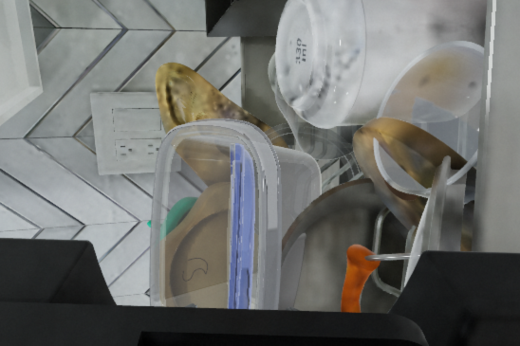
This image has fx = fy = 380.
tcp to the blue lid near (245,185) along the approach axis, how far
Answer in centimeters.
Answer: 1.9 centimeters along the approach axis.
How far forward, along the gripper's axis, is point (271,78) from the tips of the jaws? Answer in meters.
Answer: 0.223 meters from the fingertips.
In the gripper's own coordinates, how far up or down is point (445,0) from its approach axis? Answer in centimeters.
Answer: You'd move 11.2 centimeters up.
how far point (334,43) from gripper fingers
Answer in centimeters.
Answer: It's 12.5 centimeters.
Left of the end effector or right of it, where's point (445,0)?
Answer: Right, I think.
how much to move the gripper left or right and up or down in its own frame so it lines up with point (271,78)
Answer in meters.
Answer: To line the gripper up with point (271,78) in its own frame, it should move 0.026 meters to the right and 0.037 meters up.
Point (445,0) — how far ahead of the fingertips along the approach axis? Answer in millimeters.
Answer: 87 millimeters along the approach axis.
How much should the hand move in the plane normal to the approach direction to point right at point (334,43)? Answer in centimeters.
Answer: Move 4.2 centimeters to the right and 9.5 centimeters up.
